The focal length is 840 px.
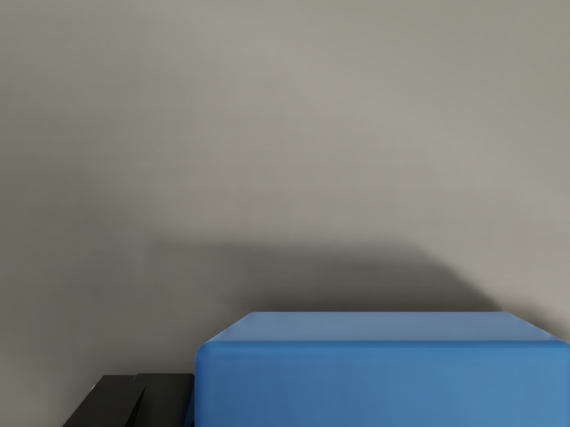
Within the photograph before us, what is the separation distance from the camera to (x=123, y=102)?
12.6 cm

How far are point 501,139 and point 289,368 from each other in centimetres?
5.7

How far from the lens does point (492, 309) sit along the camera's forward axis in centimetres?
12.0

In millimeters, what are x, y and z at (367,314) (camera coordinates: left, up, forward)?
(-11, -13, 110)

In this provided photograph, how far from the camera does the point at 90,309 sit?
0.126m

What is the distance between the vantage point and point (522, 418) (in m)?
0.078

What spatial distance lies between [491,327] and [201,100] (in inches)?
2.21

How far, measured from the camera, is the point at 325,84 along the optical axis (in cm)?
12.3

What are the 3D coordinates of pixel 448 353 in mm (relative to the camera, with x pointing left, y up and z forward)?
(-16, -13, 79)

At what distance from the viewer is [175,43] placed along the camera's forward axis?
12.5 cm

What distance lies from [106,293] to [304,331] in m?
0.045

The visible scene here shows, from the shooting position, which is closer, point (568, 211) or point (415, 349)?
point (415, 349)

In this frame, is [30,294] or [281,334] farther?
[30,294]

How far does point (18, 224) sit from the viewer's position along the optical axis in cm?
12.7

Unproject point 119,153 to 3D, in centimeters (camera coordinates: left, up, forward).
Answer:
(2.4, 0.9, 12.6)

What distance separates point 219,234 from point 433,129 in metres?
0.035

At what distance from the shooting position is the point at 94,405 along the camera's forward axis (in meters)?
0.091

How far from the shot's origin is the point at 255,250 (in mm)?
124

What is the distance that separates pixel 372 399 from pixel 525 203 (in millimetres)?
52

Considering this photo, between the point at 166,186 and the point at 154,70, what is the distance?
0.017 metres
